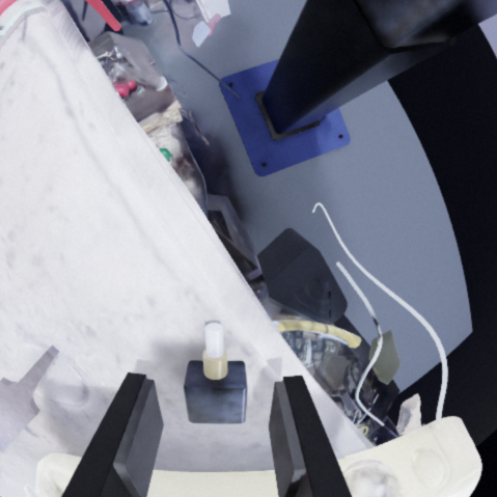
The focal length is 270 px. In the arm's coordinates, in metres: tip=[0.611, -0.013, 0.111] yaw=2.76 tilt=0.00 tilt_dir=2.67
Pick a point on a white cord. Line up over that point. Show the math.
White cord: pixel (423, 322)
Spot straight below the gripper: (216, 379)
Gap right in the image ≈ 0.275 m
Gap up in the image ≈ -0.108 m (measured parallel to the ground, though from here the point appears above the landing spot)
Image right, in the arm's axes = (cos(yaw), sin(yaw)) = (cos(2.76), sin(2.76)) = (-0.928, 0.372)
Image up, in the arm's axes = (-sin(yaw), cos(yaw)) = (-0.372, -0.928)
Move = gap right × image right + gap up × image up = 0.275 × (-0.928, 0.372) + (-0.108) × (-0.372, -0.928) = (-0.215, 0.203) m
Target = tip + move = (0.611, -0.013) + (-0.215, 0.203) = (0.396, 0.190) m
Distance to move = √((-0.215)² + 0.203²) = 0.296 m
Lined up already (within 0.02 m)? 0.296 ≥ 0.02, so no
